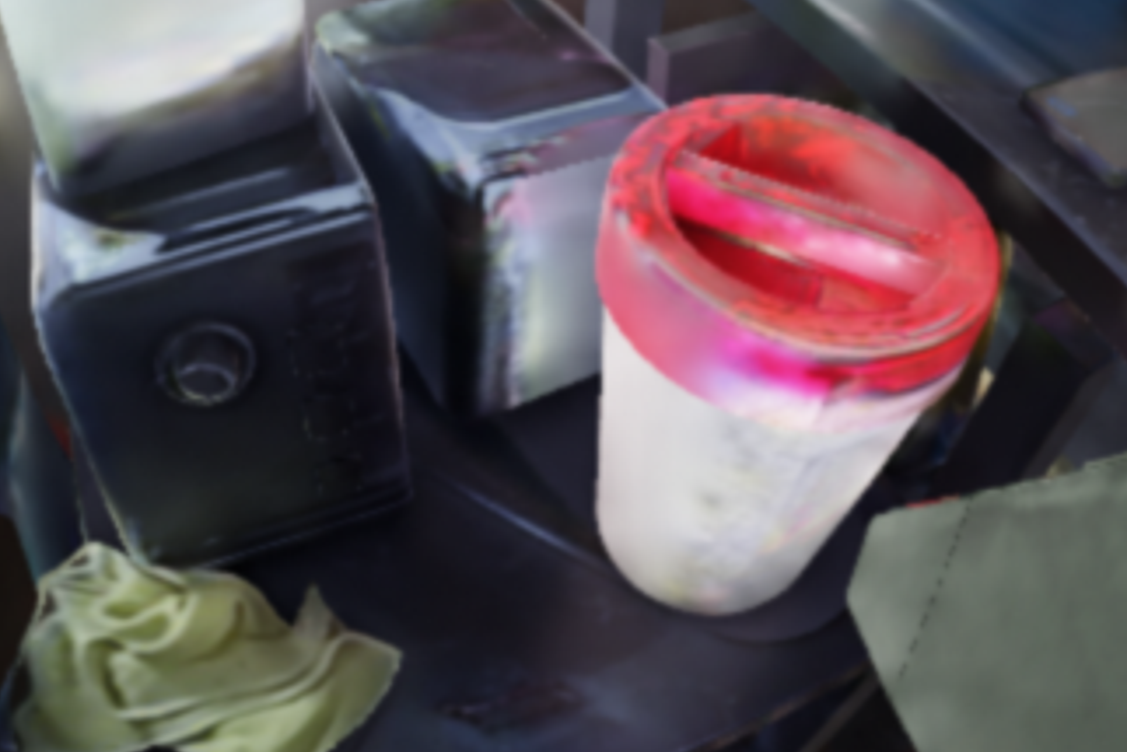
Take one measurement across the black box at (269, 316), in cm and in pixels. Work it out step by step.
Physical span ≈ 15.9 cm
Endpoints: (52, 369), (388, 288)
Span in the image = sqrt((388 - 52)^2 + (369 - 288)^2) = 346 px
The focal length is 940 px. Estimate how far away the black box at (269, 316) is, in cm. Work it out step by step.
Distance from the camera = focal length * physical span / span in the image = 940 * 15.9 / 346 = 43.2 cm
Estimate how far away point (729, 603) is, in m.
0.464
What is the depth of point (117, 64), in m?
0.381
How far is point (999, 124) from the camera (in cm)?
42.6
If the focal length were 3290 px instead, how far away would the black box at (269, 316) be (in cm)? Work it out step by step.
Distance from the camera = focal length * physical span / span in the image = 3290 * 15.9 / 346 = 151.2 cm
